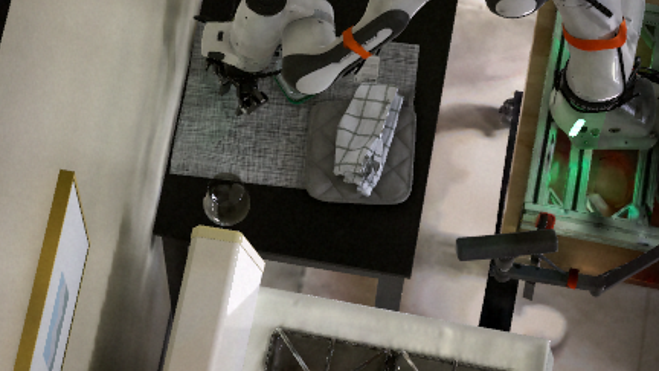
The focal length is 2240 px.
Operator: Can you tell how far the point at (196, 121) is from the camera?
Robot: 4.37 m
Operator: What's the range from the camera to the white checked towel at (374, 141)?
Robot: 4.30 m
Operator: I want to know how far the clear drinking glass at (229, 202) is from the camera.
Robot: 4.31 m
